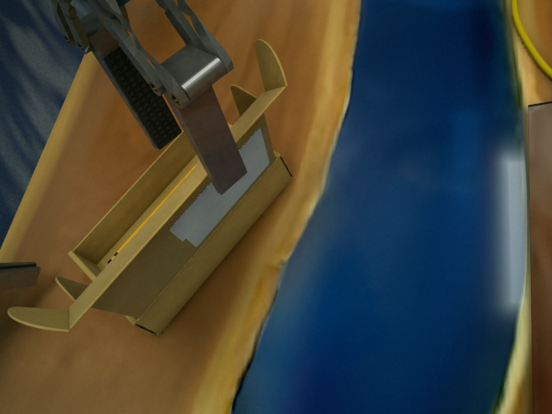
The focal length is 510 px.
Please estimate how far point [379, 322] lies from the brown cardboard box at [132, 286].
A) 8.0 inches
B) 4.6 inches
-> A) 8.0 inches
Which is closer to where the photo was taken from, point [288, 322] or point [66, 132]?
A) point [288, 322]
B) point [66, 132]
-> A) point [288, 322]
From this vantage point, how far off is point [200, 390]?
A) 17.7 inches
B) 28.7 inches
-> A) 17.7 inches
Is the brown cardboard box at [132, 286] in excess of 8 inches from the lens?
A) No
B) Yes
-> B) Yes
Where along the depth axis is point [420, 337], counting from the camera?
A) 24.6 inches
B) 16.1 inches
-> B) 16.1 inches
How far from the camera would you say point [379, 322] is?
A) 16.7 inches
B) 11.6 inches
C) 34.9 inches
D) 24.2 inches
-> A) 16.7 inches
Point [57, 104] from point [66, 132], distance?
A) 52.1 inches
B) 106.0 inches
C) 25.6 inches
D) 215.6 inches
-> A) 52.1 inches
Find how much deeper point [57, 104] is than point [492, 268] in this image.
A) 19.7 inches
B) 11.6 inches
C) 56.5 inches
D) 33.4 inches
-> C) 56.5 inches
